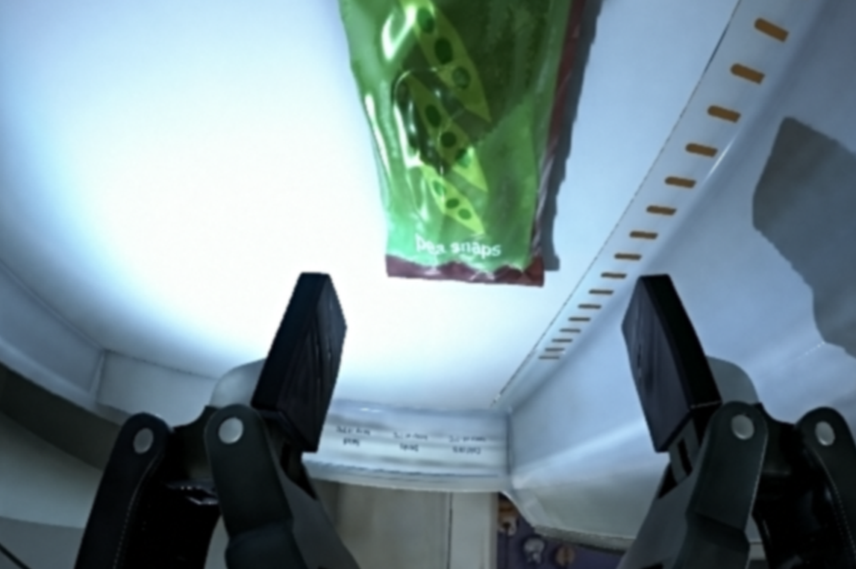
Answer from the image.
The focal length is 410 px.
the spot at pixel (x=370, y=480) lateral offset from the gripper axis: Left: 12 cm.
jaw tips to the spot at pixel (x=97, y=32) forward along the gripper's axis: 2 cm.
fingertips to the spot at pixel (x=661, y=23) along approach axis: 2 cm.
the spot at pixel (x=661, y=23) lateral offset from jaws: Right: 4 cm.
the spot at pixel (x=370, y=480) distance along gripper axis: 6 cm.
required lateral move for the spot at pixel (x=97, y=32): Left.
